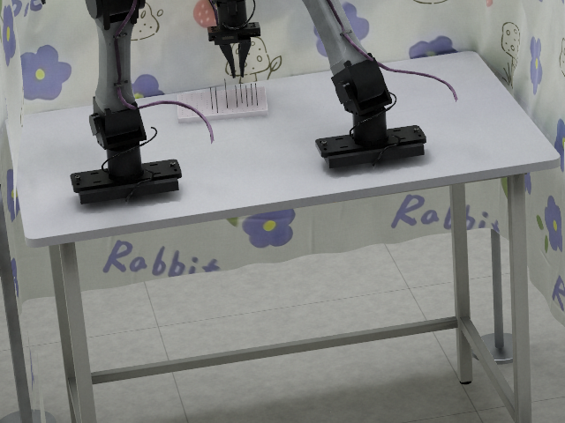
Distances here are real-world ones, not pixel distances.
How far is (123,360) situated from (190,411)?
29.4 cm

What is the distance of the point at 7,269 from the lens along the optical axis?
398.8 cm

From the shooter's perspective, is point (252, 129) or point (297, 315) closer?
point (252, 129)

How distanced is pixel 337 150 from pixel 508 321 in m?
1.145

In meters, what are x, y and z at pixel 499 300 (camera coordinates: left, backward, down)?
(-0.477, -5.010, 0.197)

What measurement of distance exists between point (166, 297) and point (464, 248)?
3.001 feet

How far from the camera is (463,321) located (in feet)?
15.933

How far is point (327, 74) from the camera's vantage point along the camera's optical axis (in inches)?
183.19

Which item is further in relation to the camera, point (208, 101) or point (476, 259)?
point (476, 259)

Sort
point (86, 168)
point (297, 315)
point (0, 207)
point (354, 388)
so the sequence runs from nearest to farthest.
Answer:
point (0, 207)
point (86, 168)
point (354, 388)
point (297, 315)

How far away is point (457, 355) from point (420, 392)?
0.114 meters

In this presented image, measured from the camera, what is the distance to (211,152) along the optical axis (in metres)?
4.331

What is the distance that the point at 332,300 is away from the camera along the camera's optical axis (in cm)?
535.0

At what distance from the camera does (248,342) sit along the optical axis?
519.4cm

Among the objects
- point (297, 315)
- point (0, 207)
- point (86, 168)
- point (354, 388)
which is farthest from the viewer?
point (297, 315)

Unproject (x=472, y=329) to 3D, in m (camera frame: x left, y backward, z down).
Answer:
(-0.403, -4.821, 0.249)

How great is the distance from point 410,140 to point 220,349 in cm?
112.6

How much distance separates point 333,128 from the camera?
14.426 feet

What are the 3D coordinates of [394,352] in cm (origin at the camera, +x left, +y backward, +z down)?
(-25.0, -510.0, 31.7)

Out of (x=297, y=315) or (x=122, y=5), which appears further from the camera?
(x=297, y=315)

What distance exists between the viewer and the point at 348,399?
4.925 metres

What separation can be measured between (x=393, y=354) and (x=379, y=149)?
99.4cm

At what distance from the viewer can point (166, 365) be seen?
4.792 metres
